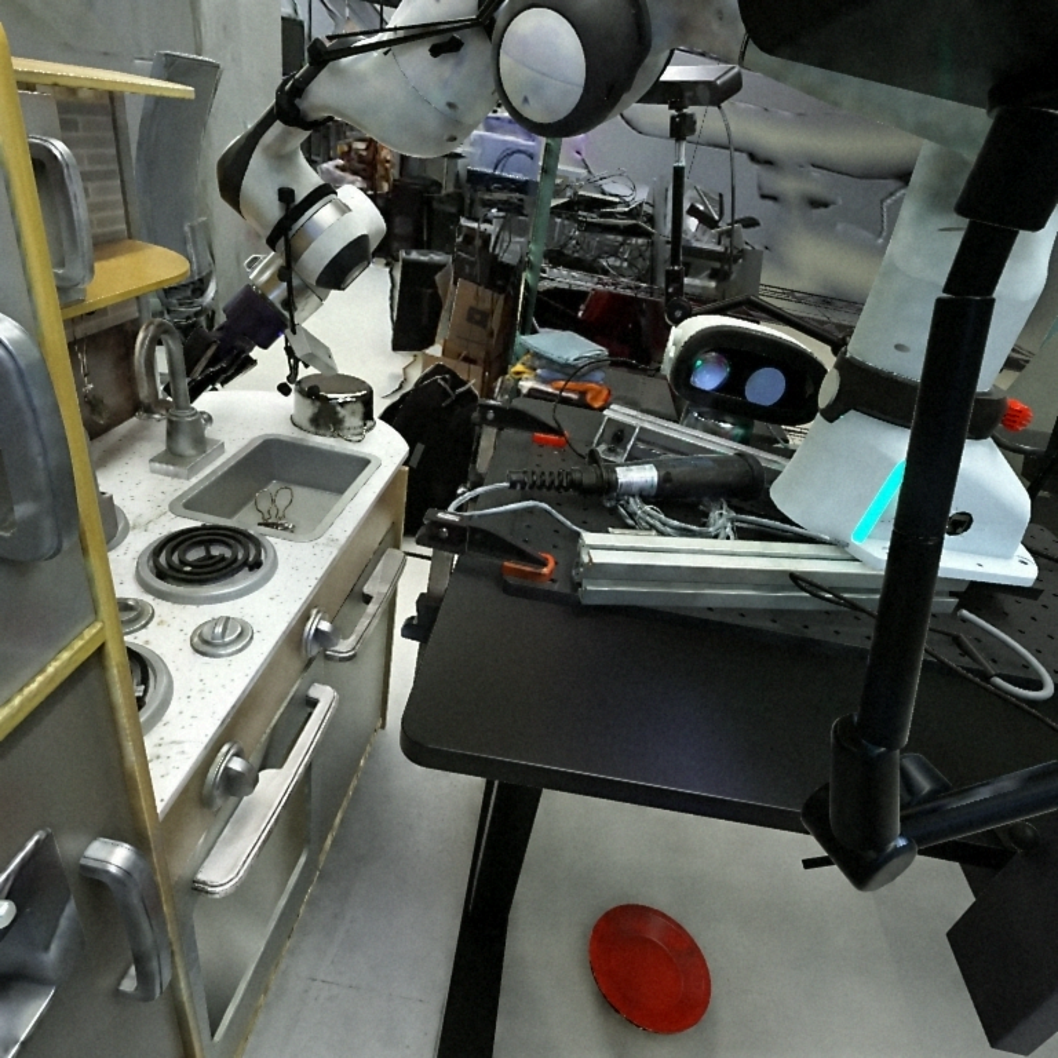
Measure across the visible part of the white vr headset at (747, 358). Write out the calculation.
Real span: about 10.2 cm
Opposite edges: (733, 414), (756, 325)
Span in the image = sqrt((756 - 733)^2 + (414 - 325)^2) = 92 px
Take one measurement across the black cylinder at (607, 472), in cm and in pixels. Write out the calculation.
Real span: about 25.0 cm
Opposite edges: (507, 470), (765, 477)
Span in the image = sqrt((765 - 507)^2 + (477 - 470)^2) = 258 px
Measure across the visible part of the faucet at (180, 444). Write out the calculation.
Real span: about 8.8 cm
Opposite edges: (150, 471), (205, 424)
Span in the image = sqrt((205 - 150)^2 + (471 - 424)^2) = 72 px
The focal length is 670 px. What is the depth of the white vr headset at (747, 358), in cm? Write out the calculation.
Distance = focal length * real span / span in the image = 670 * 10.2 / 92 = 74.3 cm
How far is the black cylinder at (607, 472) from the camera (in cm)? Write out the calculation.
Distance = focal length * real span / span in the image = 670 * 25.0 / 258 = 64.9 cm
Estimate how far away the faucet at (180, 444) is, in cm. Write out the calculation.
Distance = focal length * real span / span in the image = 670 * 8.8 / 72 = 81.9 cm
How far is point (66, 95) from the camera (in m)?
0.708
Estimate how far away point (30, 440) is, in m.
0.253
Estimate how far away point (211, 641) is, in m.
0.600
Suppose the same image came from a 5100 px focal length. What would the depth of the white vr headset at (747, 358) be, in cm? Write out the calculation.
Distance = focal length * real span / span in the image = 5100 * 10.2 / 92 = 565.4 cm
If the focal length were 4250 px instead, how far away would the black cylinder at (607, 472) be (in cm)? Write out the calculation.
Distance = focal length * real span / span in the image = 4250 * 25.0 / 258 = 411.8 cm
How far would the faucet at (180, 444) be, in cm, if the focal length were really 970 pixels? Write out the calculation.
Distance = focal length * real span / span in the image = 970 * 8.8 / 72 = 118.6 cm
